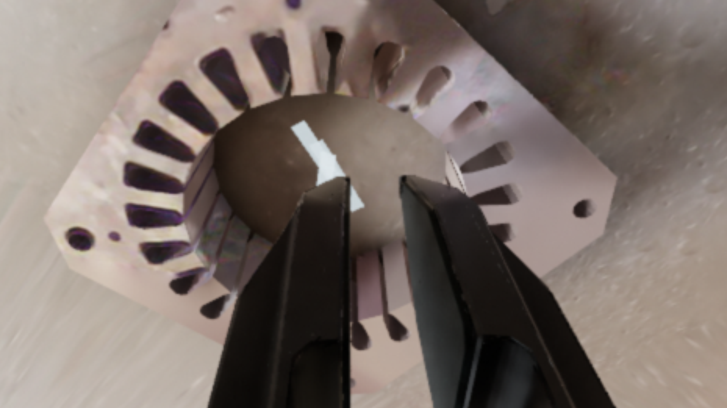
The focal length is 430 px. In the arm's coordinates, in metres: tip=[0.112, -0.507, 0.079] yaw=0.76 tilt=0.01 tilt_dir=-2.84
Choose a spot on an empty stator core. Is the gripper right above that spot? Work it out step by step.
Empty stator core: pixel (238, 41)
Going straight down, the gripper lands at: (366, 104)
Error right in the image ≈ -0.031 m
Error up in the image ≈ 0.030 m
Image right, in the arm's axes = (cos(yaw), sin(yaw)) = (cos(0.76), sin(0.76)) = (0.725, 0.689)
Image up, in the arm's axes = (-sin(yaw), cos(yaw)) = (-0.689, 0.725)
Move = error right · image right + error up · image up = -0.031 · (0.725, 0.689) + 0.030 · (-0.689, 0.725) = (-0.043, 0.000) m
New position = tip + move = (0.112, -0.507) + (-0.043, 0.000) = (0.069, -0.507) m
Distance to move = √((-0.043)² + 0.000²) = 0.043 m
Lined up (within 0.02 m)? 0.043 ≥ 0.02, so no
